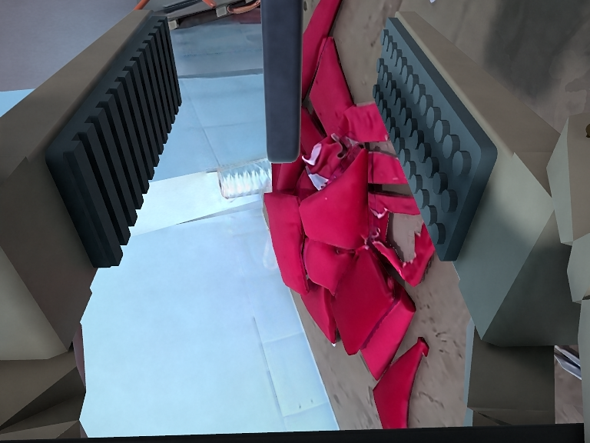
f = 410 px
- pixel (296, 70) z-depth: 13.3 cm
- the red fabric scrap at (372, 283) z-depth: 62.0 cm
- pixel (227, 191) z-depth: 112.1 cm
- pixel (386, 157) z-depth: 56.6 cm
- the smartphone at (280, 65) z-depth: 13.2 cm
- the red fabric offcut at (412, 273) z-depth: 57.9 cm
